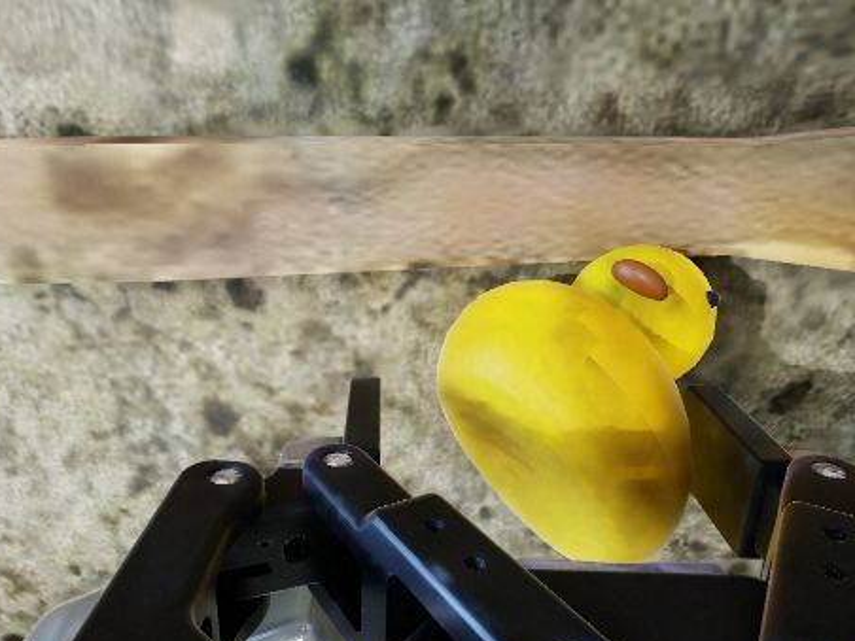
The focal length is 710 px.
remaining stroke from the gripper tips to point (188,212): 0.6 cm
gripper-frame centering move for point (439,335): Left by 2.0 cm and up by 1.1 cm
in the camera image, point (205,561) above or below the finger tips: Below
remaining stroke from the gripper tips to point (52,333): 2.0 cm
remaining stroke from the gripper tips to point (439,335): 1.9 cm
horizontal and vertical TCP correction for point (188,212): Left by 8.0 cm and up by 4.5 cm
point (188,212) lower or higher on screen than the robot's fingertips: Higher
